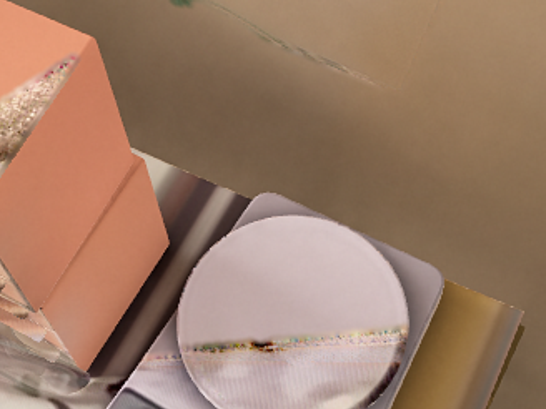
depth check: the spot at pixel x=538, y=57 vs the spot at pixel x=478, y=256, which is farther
spot at pixel x=478, y=256
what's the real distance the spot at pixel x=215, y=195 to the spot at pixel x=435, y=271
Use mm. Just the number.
156
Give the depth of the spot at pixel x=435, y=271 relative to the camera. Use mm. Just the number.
684
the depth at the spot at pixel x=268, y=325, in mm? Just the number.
662
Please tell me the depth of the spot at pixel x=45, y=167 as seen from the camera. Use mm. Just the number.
518
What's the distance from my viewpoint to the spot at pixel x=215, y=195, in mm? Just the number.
739
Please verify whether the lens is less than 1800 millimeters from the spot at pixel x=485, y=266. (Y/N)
Y
